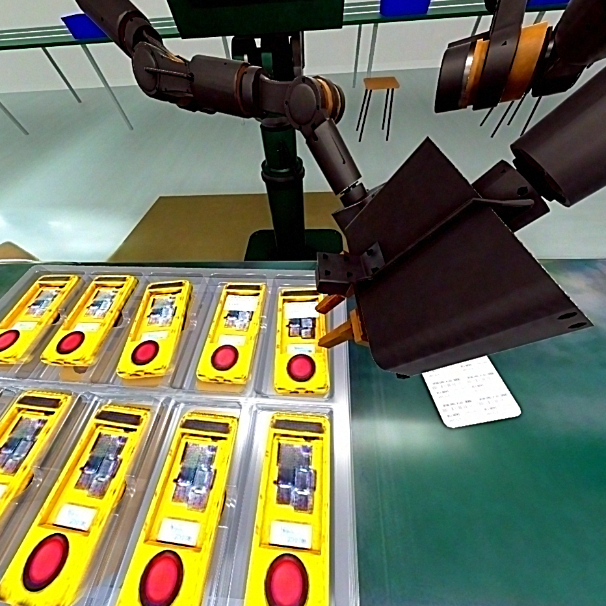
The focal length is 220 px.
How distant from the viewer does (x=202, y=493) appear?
198mm

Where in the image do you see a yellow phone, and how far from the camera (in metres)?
(242,331), 0.288 metres

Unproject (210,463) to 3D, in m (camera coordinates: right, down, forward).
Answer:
(-0.087, 0.153, 0.211)

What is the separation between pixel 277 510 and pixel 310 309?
8.08 inches

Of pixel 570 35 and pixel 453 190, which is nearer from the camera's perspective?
pixel 453 190

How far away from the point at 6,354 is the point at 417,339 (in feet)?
1.519

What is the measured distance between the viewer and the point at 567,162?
0.306 ft

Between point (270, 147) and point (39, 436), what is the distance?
0.743 m

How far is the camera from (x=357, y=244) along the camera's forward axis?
186mm

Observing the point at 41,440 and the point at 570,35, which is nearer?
the point at 570,35

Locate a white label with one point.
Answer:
(299, 307)

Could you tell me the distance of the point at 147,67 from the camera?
0.363 m

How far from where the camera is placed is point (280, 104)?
321mm

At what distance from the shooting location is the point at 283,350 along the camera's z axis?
0.886 ft

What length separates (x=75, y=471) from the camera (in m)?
0.213

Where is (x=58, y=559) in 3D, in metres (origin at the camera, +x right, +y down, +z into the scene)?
(-0.194, 0.204, 0.174)

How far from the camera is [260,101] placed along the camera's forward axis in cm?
32.9

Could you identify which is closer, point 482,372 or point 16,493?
point 16,493

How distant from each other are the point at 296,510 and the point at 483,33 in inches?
23.08
